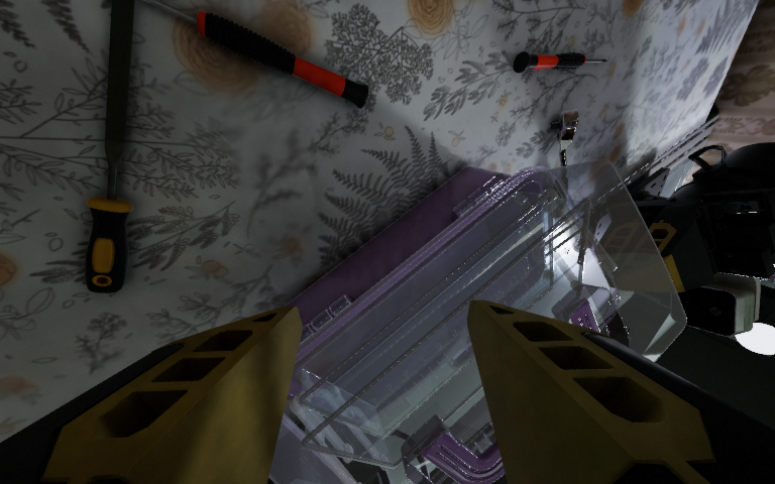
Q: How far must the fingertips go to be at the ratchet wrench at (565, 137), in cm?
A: 30.8
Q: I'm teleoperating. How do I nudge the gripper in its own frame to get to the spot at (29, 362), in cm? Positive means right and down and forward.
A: -23.2, 7.5, 3.2
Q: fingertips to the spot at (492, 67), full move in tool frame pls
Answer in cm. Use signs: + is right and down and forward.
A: 9.8, -10.2, 19.6
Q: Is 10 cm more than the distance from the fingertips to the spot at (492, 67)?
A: no
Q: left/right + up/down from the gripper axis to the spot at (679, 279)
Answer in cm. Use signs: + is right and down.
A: 23.1, 4.7
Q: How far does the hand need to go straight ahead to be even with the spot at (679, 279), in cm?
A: 7.9
